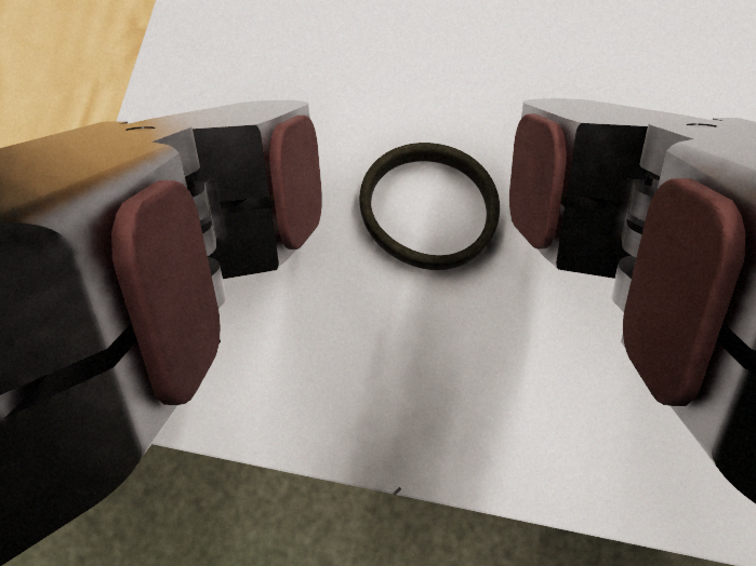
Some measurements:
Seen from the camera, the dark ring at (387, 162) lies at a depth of 16.7 centimeters.
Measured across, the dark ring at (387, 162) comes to 4.6 centimeters.
